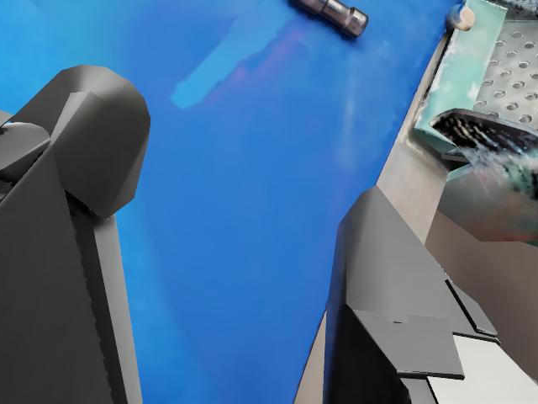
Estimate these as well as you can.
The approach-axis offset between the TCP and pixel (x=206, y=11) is 10.1 cm.
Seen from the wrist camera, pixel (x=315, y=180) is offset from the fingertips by 2.1 cm right.
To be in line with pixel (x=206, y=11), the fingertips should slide 1.1 cm left.
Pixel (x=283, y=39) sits 10.7 cm from the gripper's fingertips.
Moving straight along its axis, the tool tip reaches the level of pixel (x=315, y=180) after 7.4 cm.
